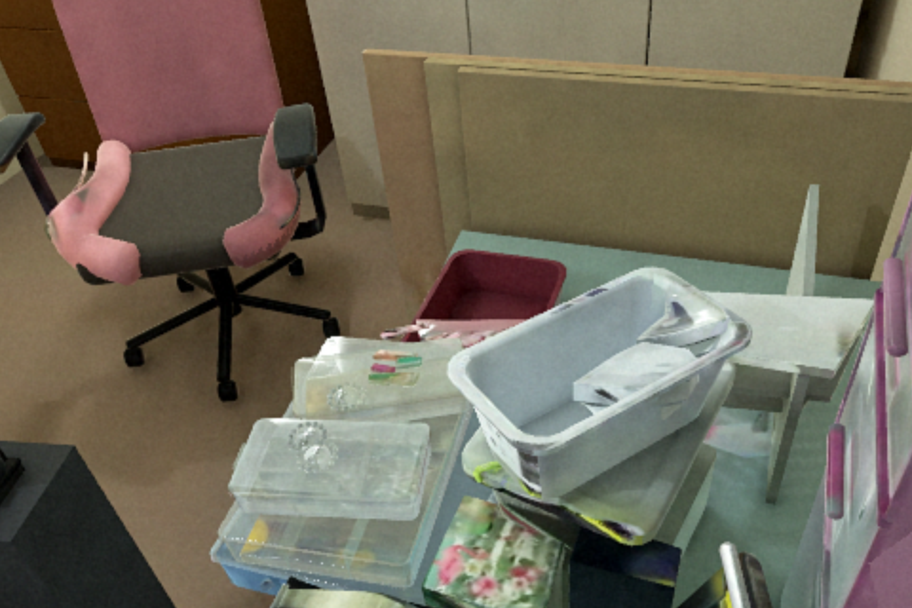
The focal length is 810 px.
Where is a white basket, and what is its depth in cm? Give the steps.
Position in the image: (525, 380)
Opposite edges: (486, 437), (720, 304)
Span in pixels = sqrt((720 - 486)^2 + (437 - 304)^2) = 269 px
Actual span: about 20.9 cm
Depth = focal length * actual span / span in pixels = 810 * 20.9 / 269 = 62.9 cm
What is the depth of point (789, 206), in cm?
106.2
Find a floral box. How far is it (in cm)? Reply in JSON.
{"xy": [496, 580], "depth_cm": 66.8}
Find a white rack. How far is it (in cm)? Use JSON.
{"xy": [774, 380], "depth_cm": 76.2}
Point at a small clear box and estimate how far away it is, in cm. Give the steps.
Position in the image: (369, 456)
Opposite edges: (233, 465), (427, 471)
Span in pixels = sqrt((427 - 233)^2 + (471 - 465)^2) = 194 px
Actual span: about 17.6 cm
Depth = focal length * actual span / span in pixels = 810 * 17.6 / 194 = 73.5 cm
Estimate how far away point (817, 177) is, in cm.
102.4
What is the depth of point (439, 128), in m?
1.170
